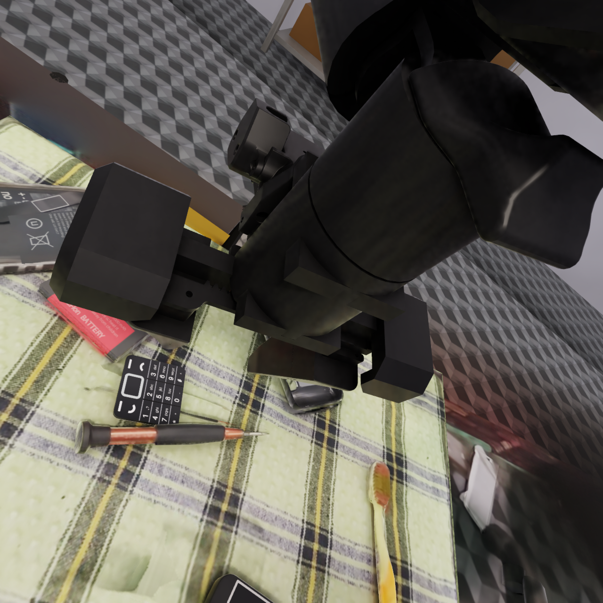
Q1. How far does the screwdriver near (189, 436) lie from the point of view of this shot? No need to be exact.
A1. 11 in

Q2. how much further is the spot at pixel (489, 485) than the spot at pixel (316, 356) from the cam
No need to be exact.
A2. 37 in

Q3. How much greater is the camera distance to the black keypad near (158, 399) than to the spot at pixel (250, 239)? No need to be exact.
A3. 4 in

